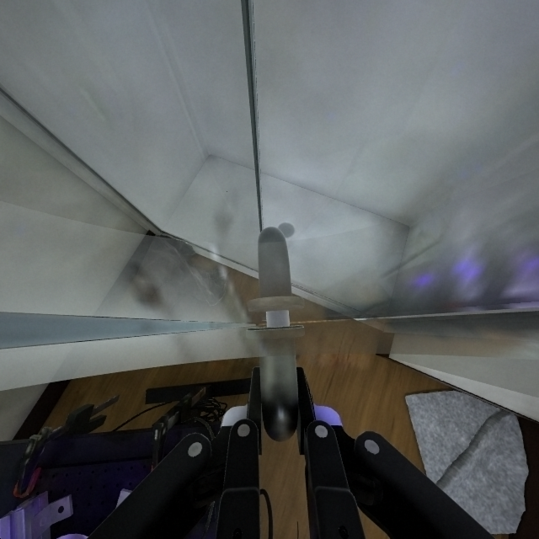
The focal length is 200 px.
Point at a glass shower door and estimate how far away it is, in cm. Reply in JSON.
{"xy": [462, 249], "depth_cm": 2.3}
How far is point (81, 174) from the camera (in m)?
0.791
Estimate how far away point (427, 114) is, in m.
0.794
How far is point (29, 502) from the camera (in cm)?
37.0
